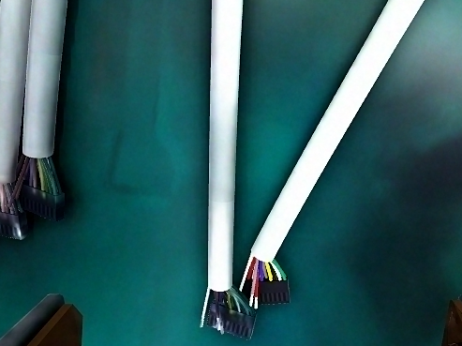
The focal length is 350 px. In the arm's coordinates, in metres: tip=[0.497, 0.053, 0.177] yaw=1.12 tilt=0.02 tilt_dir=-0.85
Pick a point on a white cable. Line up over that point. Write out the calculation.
White cable: pixel (395, 16)
Spot straight below the gripper: (270, 193)
Offset right in the picture ≈ 0.050 m
Offset up in the picture ≈ 0.082 m
Picture right, in the arm's axes = (cos(yaw), sin(yaw)) = (cos(1.12), sin(1.12)) = (0.436, 0.900)
Picture up, in the arm's axes = (-sin(yaw), cos(yaw)) = (-0.900, 0.436)
Move = offset right × picture right + offset up × picture up = 0.050 × (0.436, 0.900) + 0.082 × (-0.900, 0.436) = (-0.052, 0.081) m
New position = tip + move = (0.497, 0.053) + (-0.052, 0.081) = (0.445, 0.134) m
Distance to move = √((-0.052)² + 0.081²) = 0.096 m
Lined up to begin with (within 0.02 m)? 0.096 ≥ 0.02, so no
